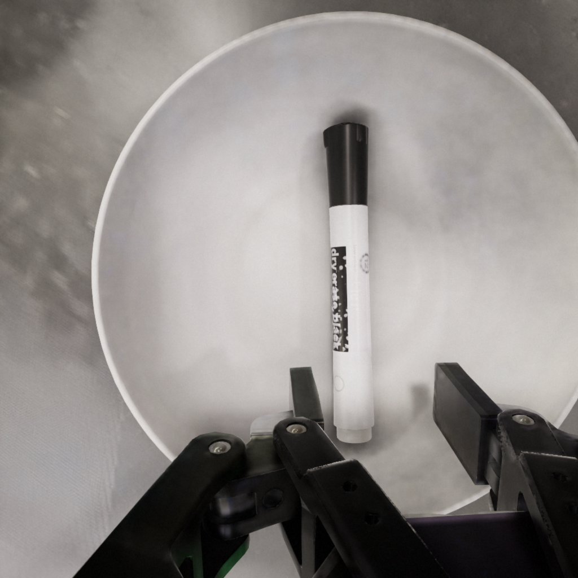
Depth of the marker @ (346, 251) from the viewer (cm)? Format: JSON

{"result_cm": 19.6}

Which one's nearer, the point at (437, 4) or the point at (482, 84)? Format: JSON

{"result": "point at (482, 84)"}

distance from camera to the point at (191, 51) (cm)? Format: JSON

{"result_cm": 22.2}

